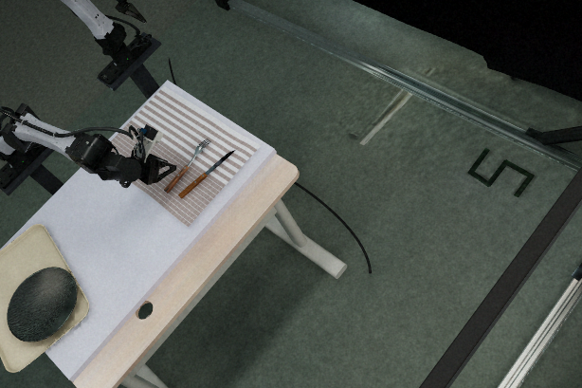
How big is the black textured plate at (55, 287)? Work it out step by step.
Actual size ≈ 20.8 cm
Opposite edges: (12, 333), (70, 275)
Size in the image = √((70 − 12)² + (333 − 275)²) = 82 px
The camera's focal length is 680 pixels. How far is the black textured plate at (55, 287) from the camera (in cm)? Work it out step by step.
Distance = focal length × actual size / size in the image = 680 × 20.8 / 82 = 172.5 cm
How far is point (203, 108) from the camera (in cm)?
207.1
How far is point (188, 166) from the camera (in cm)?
194.9
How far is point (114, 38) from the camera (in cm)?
212.5
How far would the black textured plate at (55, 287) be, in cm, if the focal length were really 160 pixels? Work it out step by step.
Distance = focal length × actual size / size in the image = 160 × 20.8 / 82 = 40.6 cm
